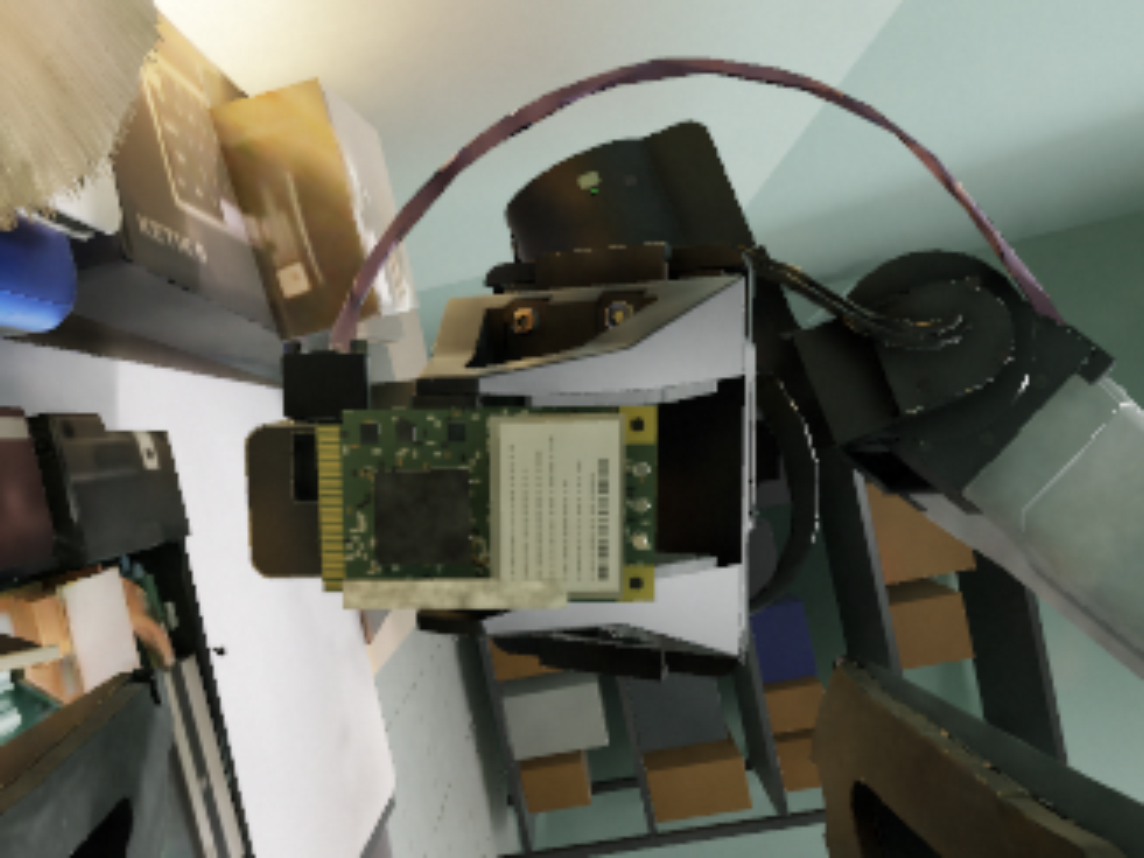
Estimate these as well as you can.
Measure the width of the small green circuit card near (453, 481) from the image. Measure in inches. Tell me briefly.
Approximately 1.2 inches.
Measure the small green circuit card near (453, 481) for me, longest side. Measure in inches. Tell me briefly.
2.0 inches end to end.
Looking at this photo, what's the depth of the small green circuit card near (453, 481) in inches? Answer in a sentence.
That's 4.9 inches.
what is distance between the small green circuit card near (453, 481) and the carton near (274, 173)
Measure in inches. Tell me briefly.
About 12.6 inches.
